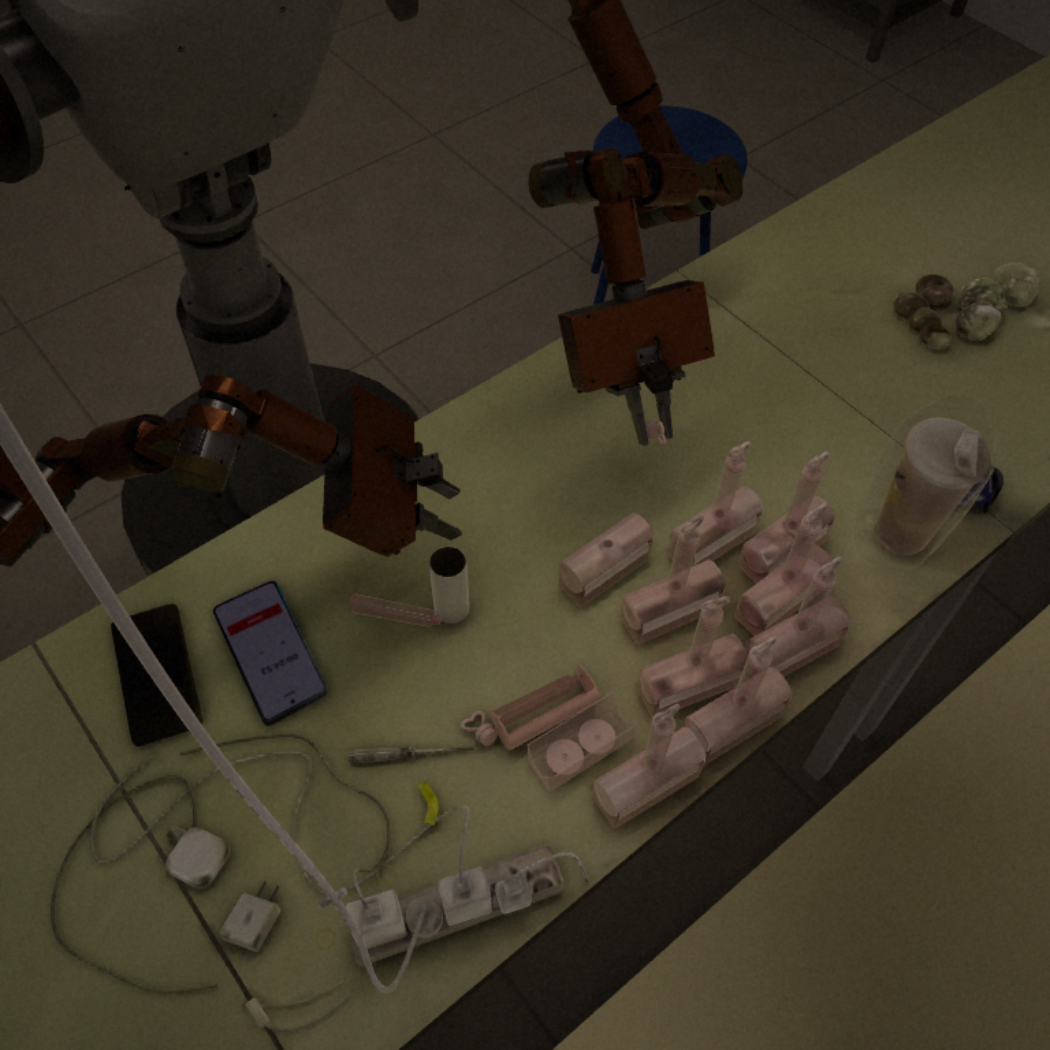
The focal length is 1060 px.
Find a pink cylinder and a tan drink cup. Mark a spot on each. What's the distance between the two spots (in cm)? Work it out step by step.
Pink cylinder: pixel (715, 669), depth ≈ 113.7 cm
Tan drink cup: pixel (912, 492), depth ≈ 115.7 cm
Offset in the image plane ≈ 28.9 cm
Depth offset = 115.7 - 113.7 = 2.0 cm
Total distance = √(offset in the image plane² + depth offset²) = √(28.9² + 2.0²) = 29.0 cm
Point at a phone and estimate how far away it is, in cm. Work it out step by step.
Position in the image: (293, 687)
Edges: (238, 668), (303, 637)
Apparent span = √((303 - 238)² + (668 - 637)²) = 72 px
Actual span ≈ 7.8 cm
Distance from the camera = focal length · actual span / apparent span = 1060 · 7.8 / 72 = 114.8 cm
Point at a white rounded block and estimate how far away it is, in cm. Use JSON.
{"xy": [194, 860], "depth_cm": 105.4}
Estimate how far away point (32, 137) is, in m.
0.941
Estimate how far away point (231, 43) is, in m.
1.009
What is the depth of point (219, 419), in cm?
93.8
